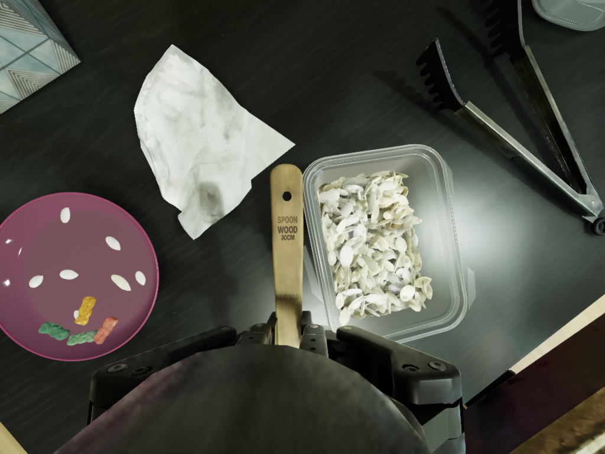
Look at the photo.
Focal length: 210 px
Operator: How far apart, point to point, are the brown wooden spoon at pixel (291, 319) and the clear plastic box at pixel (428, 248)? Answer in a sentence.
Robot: In the real scene, the brown wooden spoon at pixel (291, 319) and the clear plastic box at pixel (428, 248) are separated by 6.5 inches, point to point.
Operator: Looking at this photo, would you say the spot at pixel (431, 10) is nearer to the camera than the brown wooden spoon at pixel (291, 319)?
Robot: No
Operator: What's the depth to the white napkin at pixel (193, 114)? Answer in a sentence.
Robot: The white napkin at pixel (193, 114) has a depth from the camera of 9.6 inches.
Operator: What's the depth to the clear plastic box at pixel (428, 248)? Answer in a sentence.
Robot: The clear plastic box at pixel (428, 248) appears at a camera distance of 8.8 inches.
